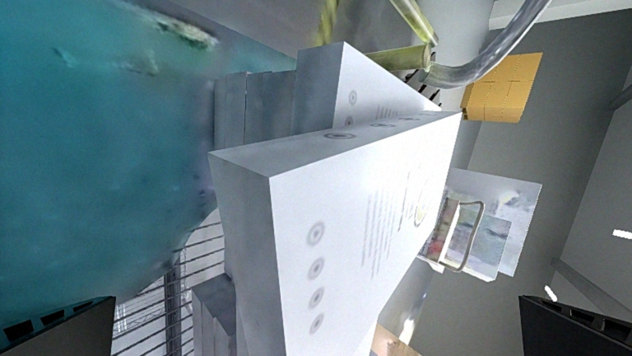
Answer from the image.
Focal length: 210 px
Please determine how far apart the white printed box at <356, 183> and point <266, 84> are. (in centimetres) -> I get 9.3 centimeters.
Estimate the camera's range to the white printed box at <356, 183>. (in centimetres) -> It's 6.6 centimeters away.
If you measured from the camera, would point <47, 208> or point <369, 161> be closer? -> Point <369, 161>, it seems.
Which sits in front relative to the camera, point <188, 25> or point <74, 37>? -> Looks like point <74, 37>.
